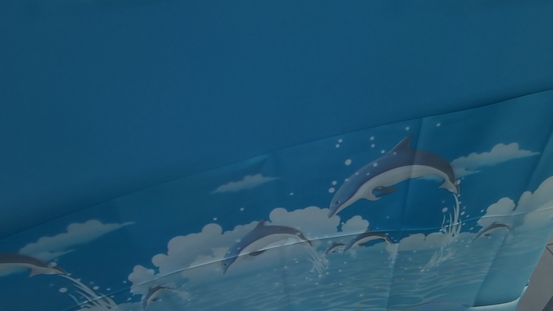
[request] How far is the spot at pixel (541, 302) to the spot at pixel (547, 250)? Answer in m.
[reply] about 0.30 m
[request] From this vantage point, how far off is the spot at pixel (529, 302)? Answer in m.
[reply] about 1.63 m
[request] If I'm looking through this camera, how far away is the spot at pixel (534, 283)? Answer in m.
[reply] about 1.69 m
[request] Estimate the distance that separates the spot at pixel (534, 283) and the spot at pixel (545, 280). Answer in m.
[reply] about 0.06 m
